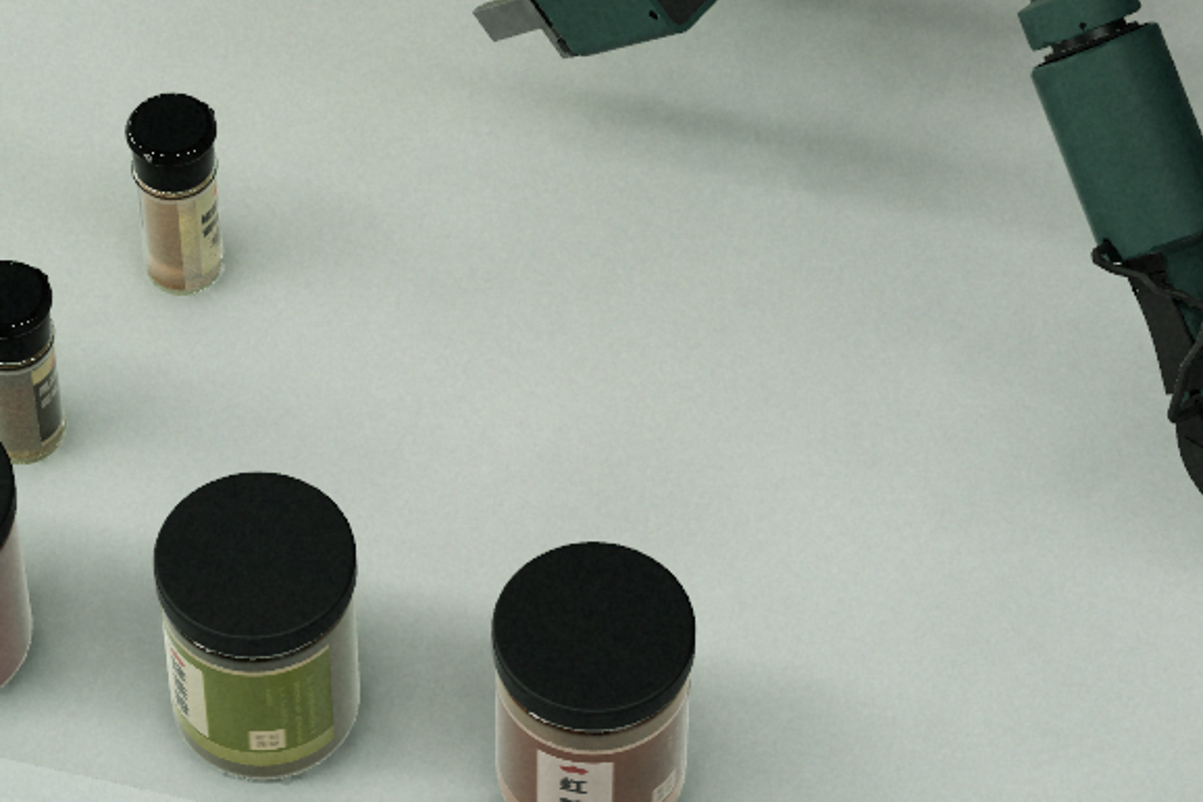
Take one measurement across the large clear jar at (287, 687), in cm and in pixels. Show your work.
Actual span ~ 8.2 cm
Edge pixels: (171, 695), (359, 683)
Apparent span = sqrt((359 - 171)**2 + (695 - 683)**2) = 188 px
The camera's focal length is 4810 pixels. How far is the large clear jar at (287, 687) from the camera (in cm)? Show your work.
Distance from the camera = focal length * actual span / apparent span = 4810 * 8.2 / 188 = 209.8 cm
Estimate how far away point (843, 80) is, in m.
2.35
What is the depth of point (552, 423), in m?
2.22
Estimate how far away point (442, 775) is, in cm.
210.1
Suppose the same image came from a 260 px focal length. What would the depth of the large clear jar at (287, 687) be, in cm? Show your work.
Distance from the camera = focal length * actual span / apparent span = 260 * 8.2 / 188 = 11.3 cm
